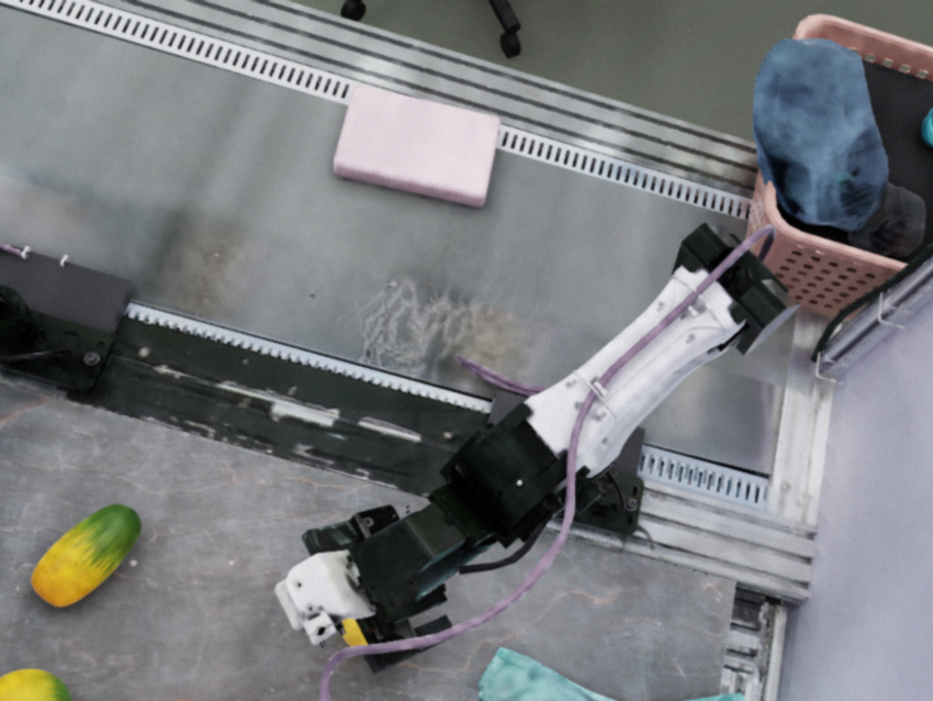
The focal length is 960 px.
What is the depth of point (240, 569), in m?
1.020
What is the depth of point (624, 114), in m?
1.289
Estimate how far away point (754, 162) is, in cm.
129.5
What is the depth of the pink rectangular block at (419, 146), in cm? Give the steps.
Physical span ≈ 18.9 cm
Edges: (342, 128), (492, 163)
Apparent span = sqrt((492 - 342)^2 + (163 - 128)^2) = 154 px
Depth = focal length * physical span / apparent span = 960 * 18.9 / 154 = 117.8 cm
